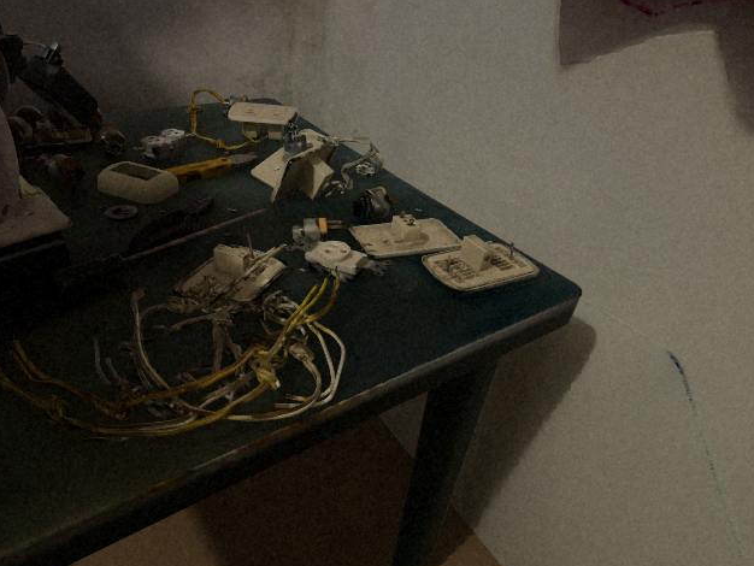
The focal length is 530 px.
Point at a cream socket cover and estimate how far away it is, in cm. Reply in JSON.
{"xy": [119, 182], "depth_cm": 66.0}
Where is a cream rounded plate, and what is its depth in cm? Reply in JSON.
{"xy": [495, 266], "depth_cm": 58.8}
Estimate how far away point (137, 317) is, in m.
0.437
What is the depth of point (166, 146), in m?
0.767
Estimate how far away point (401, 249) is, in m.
0.611
